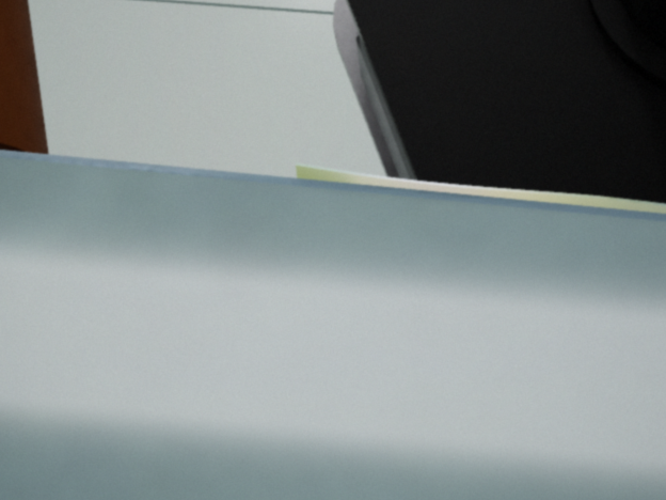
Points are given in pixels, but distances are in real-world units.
est. distance pixel (606, 114) to pixel (383, 71) - 0.14 m
camera range to pixel (448, 113) - 1.30 m
sensor-to-pixel (545, 98) distance - 1.30 m
3D dist pixel (522, 75) to pixel (26, 100) - 0.86 m
